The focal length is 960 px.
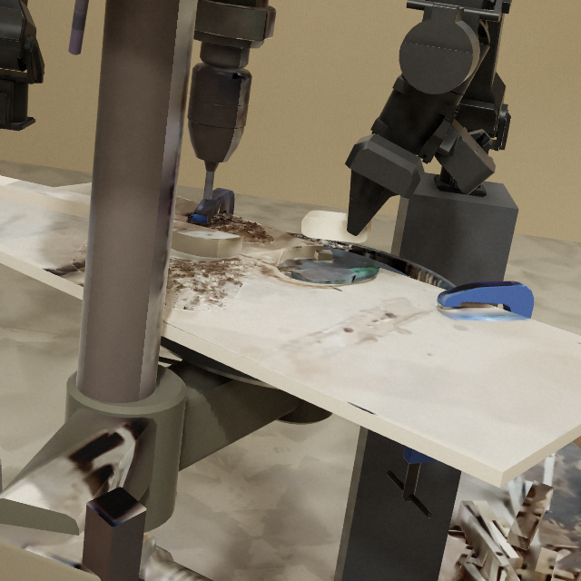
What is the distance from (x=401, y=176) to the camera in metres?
0.785

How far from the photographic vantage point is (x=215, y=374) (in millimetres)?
814

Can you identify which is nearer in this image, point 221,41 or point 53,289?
point 221,41

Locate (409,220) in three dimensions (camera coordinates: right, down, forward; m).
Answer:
(0.154, -0.091, 1.244)

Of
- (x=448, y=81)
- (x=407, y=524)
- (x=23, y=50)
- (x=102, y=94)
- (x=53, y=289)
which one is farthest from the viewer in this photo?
(x=53, y=289)

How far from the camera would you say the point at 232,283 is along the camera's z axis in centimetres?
83.1

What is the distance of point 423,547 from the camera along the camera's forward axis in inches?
55.43

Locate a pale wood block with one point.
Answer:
(326, 231)

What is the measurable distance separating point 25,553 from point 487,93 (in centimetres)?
82.6

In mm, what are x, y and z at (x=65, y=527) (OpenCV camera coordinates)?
(-140, 148, 599)

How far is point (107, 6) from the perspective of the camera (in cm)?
62.7

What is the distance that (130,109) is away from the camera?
2.082 ft

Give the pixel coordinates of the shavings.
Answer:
[203, 280]

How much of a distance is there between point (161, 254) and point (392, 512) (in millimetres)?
823

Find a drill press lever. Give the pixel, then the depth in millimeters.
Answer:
[75,27], 907 millimeters

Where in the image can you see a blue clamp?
(510,290)

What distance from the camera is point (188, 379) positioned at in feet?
2.625

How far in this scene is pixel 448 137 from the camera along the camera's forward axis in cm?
83.6

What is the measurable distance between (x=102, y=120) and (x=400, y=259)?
45.0 cm

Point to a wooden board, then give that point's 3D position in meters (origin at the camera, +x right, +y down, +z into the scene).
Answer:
(69, 206), at (-0.220, -0.084, 0.959)

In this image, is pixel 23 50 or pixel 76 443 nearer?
pixel 76 443

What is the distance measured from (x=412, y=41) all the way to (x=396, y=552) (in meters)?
0.885
